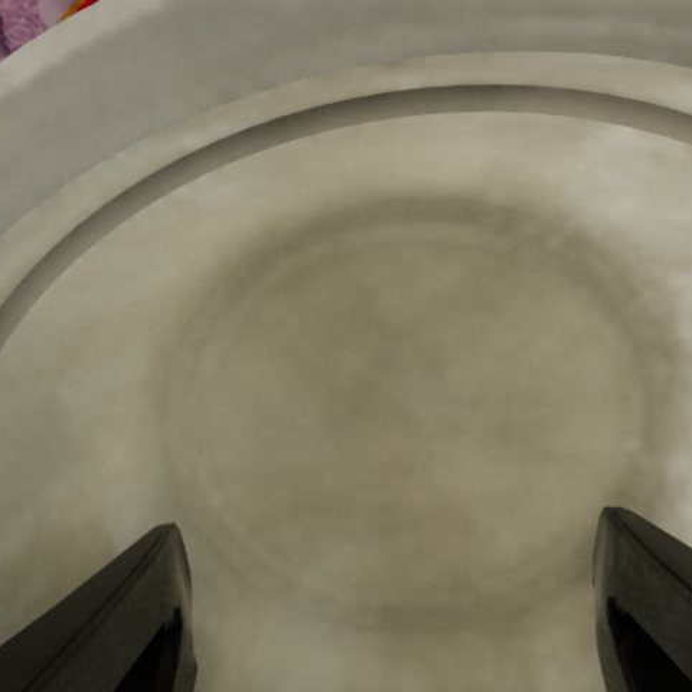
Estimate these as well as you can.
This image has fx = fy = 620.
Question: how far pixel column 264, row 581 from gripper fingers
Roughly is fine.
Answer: 5 cm

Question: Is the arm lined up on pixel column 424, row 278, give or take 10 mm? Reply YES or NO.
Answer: NO

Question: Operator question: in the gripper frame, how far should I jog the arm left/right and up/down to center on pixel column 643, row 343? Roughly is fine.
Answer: Right 5 cm / up 2 cm

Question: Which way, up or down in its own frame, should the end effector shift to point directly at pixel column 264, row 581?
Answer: Down

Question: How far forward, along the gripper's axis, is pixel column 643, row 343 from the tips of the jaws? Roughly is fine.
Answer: 3 cm

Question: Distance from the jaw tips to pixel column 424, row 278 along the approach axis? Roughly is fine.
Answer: 3 cm

